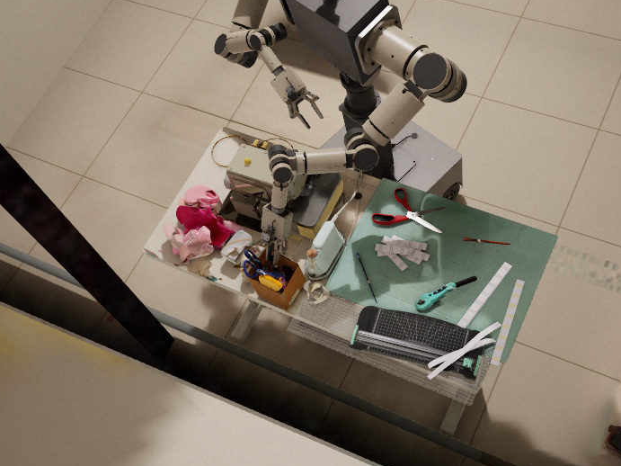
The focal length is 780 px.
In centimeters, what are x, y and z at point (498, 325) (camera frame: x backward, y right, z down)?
(-228.5, 55.2, 27.1)

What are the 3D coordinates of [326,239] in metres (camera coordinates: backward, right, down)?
(-2.405, 0.050, 0.021)

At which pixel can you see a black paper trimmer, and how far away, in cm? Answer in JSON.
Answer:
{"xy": [392, 341], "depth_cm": 230.3}

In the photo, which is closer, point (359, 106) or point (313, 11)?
point (313, 11)

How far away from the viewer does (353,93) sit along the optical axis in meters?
2.757

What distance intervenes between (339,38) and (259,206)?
58.2cm

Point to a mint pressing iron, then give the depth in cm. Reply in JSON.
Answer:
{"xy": [319, 255], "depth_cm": 239.7}

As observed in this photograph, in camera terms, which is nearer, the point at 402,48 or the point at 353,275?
the point at 402,48

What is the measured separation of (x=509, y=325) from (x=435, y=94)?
0.705 metres

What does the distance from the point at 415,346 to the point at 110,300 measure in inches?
45.61

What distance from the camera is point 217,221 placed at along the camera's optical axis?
8.428 feet

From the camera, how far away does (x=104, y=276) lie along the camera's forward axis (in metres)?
2.732

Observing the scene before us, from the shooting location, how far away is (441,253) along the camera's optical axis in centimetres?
243.6

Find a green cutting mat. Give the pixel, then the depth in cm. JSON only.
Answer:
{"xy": [455, 221], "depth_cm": 248.1}

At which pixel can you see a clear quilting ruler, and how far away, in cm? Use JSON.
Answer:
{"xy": [331, 322], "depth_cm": 238.7}

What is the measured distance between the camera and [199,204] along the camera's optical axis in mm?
2607

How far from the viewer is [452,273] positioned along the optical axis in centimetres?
239.7

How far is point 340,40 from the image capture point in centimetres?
238.4

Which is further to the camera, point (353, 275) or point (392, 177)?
point (392, 177)

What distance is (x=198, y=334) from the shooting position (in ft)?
10.545

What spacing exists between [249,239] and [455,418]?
1.087 m

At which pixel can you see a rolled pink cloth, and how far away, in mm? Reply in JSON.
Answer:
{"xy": [204, 194], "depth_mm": 2607}
